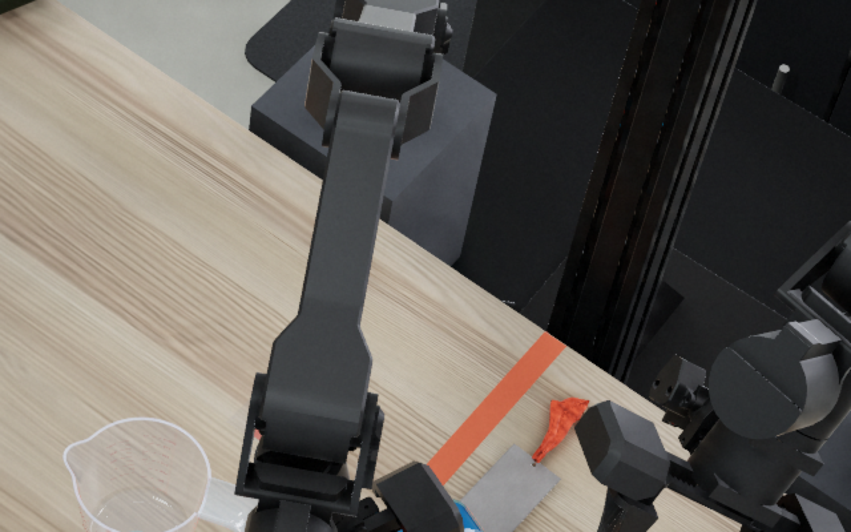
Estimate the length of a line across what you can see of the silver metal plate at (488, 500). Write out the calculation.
Actual size: about 4.3 cm
Edges: (513, 444), (557, 483)
Size in the image = sqrt((557 - 513)^2 + (483 - 444)^2) = 59 px
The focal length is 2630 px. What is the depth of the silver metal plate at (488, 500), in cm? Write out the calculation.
Depth = focal length * actual size / size in the image = 2630 * 4.3 / 59 = 191.7 cm
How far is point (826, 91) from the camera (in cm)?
251.2
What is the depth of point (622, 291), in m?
1.99
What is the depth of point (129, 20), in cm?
304.8
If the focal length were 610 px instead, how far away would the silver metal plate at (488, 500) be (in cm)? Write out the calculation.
Depth = focal length * actual size / size in the image = 610 * 4.3 / 59 = 44.5 cm
